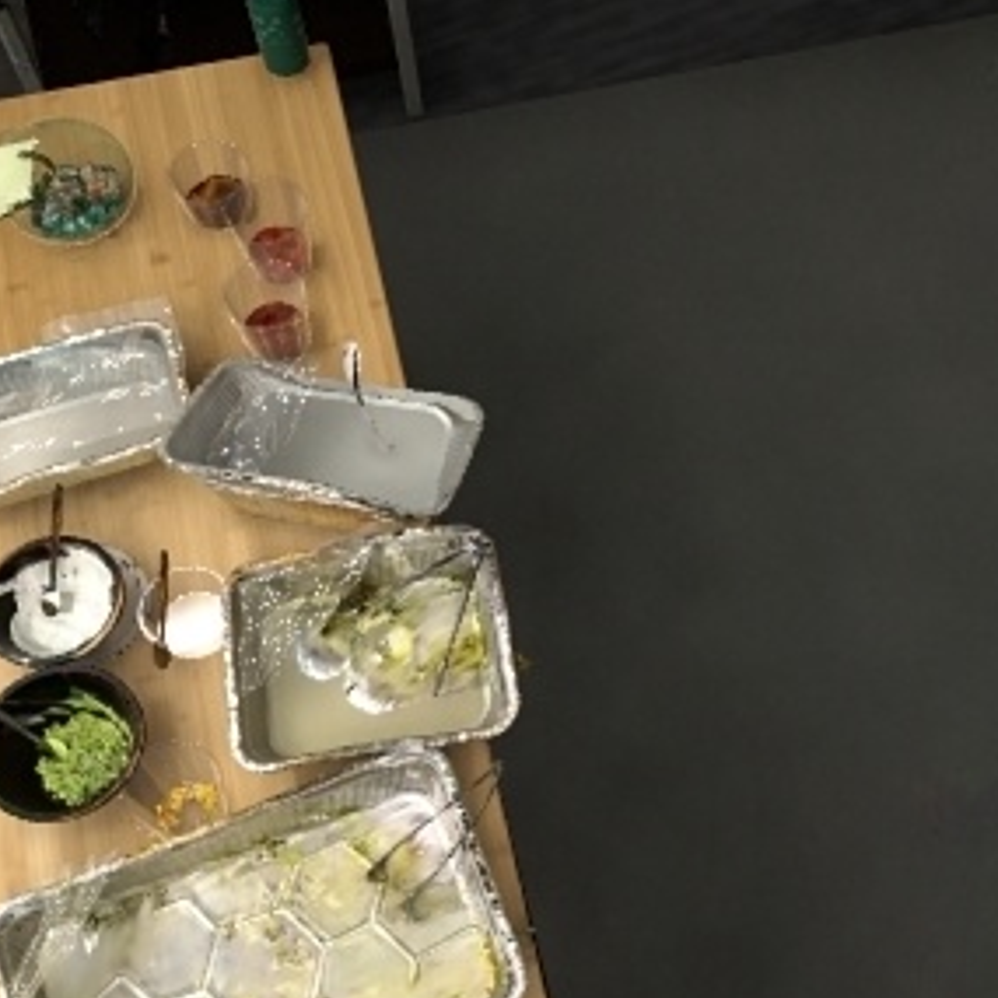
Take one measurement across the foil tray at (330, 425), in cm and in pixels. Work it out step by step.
Actual size ~ 21.6 cm
Edge pixels: (280, 521), (360, 360)
Size in the image = sqrt((360 - 280)**2 + (521 - 360)**2) = 180 px
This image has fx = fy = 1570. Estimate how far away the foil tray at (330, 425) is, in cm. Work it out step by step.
Depth = focal length * actual size / size in the image = 1570 * 21.6 / 180 = 188.4 cm
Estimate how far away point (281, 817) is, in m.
1.707
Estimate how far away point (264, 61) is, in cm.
219.5
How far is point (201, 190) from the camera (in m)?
2.111
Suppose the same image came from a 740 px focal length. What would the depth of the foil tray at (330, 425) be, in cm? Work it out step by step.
Depth = focal length * actual size / size in the image = 740 * 21.6 / 180 = 88.8 cm
